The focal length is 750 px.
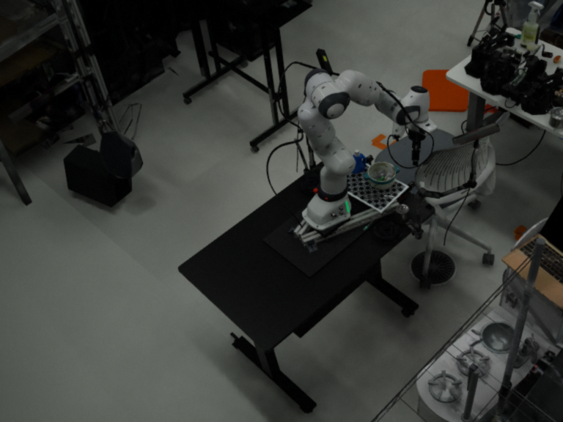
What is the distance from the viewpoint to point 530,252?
3031 millimetres

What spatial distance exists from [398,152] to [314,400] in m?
1.333

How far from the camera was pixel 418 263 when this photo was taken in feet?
13.490

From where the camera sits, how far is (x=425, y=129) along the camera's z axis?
120.28 inches

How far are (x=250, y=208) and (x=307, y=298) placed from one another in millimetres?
1503

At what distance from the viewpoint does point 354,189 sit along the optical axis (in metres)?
3.387

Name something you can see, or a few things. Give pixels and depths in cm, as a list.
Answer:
- spray bottle [528,36]: 417.3 cm
- white pot [380,167]: 342.3 cm

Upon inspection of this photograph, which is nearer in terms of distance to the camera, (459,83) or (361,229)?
(361,229)

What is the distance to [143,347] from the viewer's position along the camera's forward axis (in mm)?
3925

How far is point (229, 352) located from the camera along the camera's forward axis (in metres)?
3.854

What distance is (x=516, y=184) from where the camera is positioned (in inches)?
174.58

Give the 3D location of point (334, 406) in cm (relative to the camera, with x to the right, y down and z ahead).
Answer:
(25.4, 93.6, 359.1)

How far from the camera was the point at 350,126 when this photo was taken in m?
4.922

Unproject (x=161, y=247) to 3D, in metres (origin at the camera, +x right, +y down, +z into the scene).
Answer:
(-0.698, 0.211, 4.379)

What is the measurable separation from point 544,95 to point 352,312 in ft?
4.868

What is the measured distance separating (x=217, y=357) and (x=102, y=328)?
2.208 feet

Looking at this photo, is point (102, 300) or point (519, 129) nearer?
point (102, 300)

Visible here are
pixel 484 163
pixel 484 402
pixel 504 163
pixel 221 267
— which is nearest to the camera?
pixel 484 402
